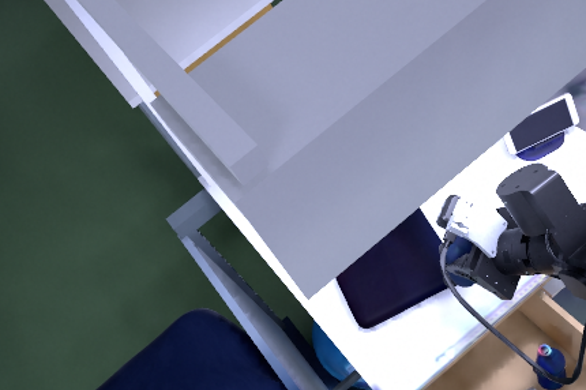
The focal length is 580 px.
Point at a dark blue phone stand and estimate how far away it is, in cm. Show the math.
Position in the image: (545, 146)
Edge pixels: (521, 159), (563, 139)
Span in the image = √((563 - 521)² + (159 - 139)²) = 47 px
Real span ≈ 7.6 cm
Depth = focal length · real span / span in the image = 580 · 7.6 / 47 = 93.8 cm
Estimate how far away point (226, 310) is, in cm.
185.8
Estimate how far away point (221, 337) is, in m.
1.042
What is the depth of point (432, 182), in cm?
46.2
